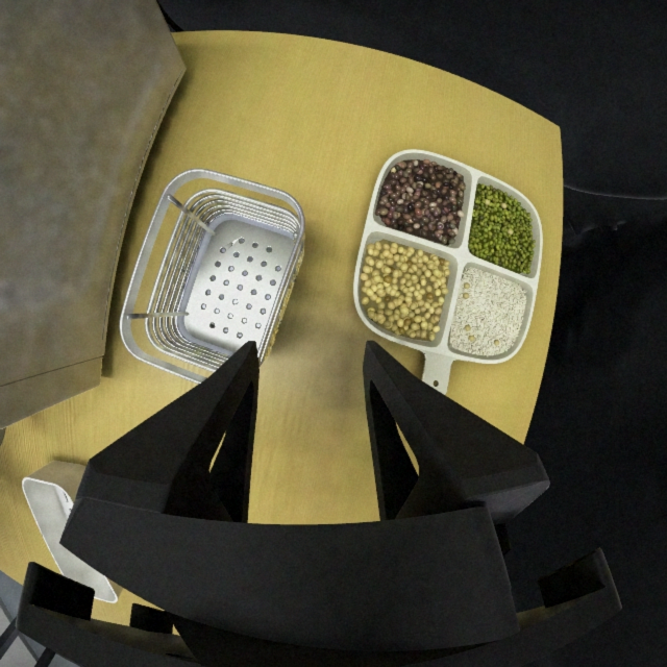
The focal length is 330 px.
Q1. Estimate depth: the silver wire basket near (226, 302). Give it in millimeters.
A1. About 233 mm from the camera.

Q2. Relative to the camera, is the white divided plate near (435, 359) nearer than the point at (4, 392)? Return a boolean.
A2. false

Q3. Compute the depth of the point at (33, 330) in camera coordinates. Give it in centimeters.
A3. About 13.1 cm from the camera.

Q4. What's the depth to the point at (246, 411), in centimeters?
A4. 10.3 cm, roughly.

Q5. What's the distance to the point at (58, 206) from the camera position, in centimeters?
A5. Roughly 13.1 cm from the viewpoint.

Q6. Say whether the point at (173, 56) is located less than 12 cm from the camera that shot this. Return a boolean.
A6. false

